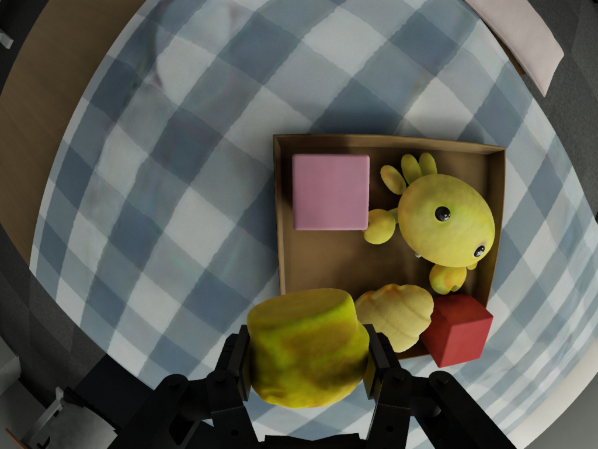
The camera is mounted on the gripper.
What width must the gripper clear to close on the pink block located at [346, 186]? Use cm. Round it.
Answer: 5 cm
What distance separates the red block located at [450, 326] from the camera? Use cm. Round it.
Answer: 19 cm
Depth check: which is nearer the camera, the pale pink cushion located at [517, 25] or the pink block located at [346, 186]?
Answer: The pink block
